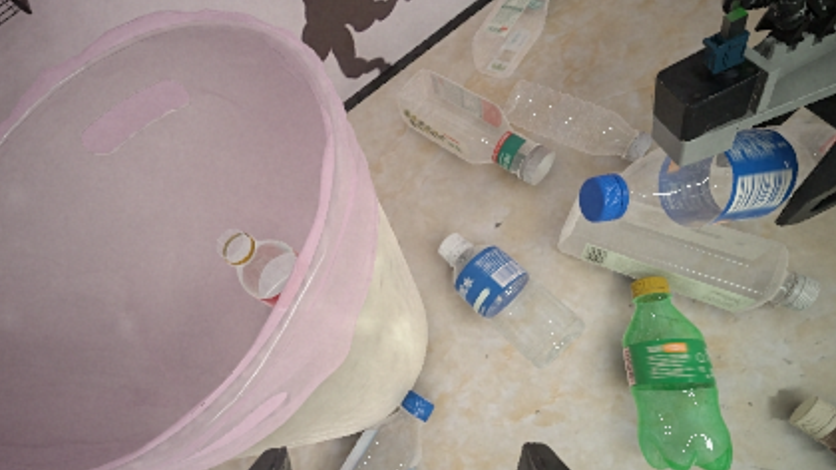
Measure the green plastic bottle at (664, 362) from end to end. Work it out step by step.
Actual size ≈ 14.4 cm
Edges: (646, 289), (691, 467)
Size in pixels = sqrt((691 - 646)^2 + (467 - 289)^2) = 184 px
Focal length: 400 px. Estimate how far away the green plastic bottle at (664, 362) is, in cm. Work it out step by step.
Depth = focal length * actual size / size in pixels = 400 * 14.4 / 184 = 31.3 cm
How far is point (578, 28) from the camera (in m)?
0.520
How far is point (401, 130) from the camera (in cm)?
54.4
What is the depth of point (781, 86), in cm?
19.3
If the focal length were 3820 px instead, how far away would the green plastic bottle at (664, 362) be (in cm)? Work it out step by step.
Depth = focal length * actual size / size in pixels = 3820 * 14.4 / 184 = 299.0 cm
